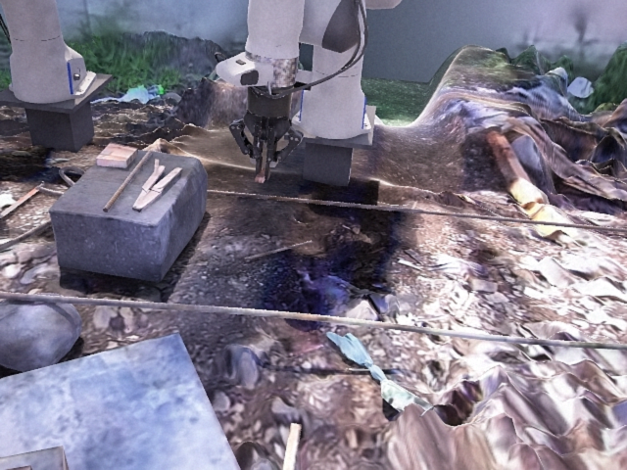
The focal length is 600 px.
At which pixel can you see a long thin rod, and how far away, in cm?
(516, 339), 89.2 cm

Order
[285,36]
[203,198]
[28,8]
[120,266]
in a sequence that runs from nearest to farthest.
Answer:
[285,36] → [120,266] → [203,198] → [28,8]

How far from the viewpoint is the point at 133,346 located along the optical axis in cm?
79.2

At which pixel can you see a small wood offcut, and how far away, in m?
[122, 155], 1.113 m

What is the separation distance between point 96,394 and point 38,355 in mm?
138

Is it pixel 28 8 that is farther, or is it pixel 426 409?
pixel 28 8

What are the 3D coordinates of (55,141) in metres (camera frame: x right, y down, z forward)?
(-0.654, -0.237, 1.512)

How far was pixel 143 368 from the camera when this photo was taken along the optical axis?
0.758 metres

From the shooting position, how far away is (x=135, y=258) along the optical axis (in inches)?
38.93

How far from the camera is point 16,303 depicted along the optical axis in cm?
83.6

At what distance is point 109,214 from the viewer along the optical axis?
0.958 m

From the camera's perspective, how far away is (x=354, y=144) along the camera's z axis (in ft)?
4.410

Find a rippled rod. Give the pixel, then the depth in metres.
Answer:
(116, 198), 0.994 metres

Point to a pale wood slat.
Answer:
[292, 453]

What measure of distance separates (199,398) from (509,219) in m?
0.805

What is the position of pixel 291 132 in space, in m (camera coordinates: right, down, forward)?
(-0.038, -0.178, 1.037)

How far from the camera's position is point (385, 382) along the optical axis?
843 millimetres

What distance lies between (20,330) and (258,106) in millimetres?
494

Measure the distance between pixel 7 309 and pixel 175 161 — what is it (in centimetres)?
44.9

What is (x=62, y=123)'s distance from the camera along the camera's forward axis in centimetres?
148.2

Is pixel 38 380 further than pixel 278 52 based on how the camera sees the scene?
No

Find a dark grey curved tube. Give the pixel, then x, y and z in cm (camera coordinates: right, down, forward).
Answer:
(40,189), at (-57.1, -9.5, 124.9)

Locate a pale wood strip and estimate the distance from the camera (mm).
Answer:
[146,194], 1018 mm
